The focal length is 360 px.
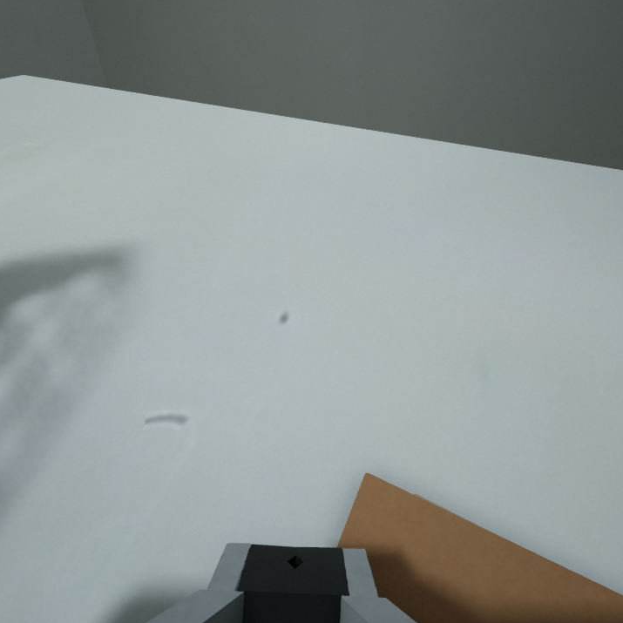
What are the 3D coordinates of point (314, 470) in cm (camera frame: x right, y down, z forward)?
(0.1, 6.9, 15.5)

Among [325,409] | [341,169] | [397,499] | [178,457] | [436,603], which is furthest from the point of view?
[341,169]

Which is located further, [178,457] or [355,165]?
[355,165]

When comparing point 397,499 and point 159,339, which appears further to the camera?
point 159,339

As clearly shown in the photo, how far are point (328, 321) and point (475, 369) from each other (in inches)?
3.50

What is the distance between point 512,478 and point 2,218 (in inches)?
15.78

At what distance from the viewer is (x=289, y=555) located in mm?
70

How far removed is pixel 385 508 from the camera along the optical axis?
0.12 meters

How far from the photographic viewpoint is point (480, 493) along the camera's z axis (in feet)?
0.49

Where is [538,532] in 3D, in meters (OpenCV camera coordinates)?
(0.090, 0.088, 0.139)

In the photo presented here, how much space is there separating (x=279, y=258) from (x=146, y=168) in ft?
0.72

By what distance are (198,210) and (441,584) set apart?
31.1cm

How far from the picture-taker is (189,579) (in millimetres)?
125

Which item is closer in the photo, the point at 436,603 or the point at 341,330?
the point at 436,603

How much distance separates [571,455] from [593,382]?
56 millimetres

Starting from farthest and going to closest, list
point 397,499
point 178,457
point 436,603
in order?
point 178,457
point 397,499
point 436,603

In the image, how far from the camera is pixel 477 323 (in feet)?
0.75

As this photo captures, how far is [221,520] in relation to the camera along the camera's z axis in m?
0.14

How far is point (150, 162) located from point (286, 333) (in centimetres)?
30.1

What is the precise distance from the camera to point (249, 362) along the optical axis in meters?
0.20

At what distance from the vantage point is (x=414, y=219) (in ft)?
1.08

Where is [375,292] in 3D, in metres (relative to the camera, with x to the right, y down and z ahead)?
(0.045, -0.013, 0.247)

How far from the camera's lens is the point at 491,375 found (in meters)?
0.20
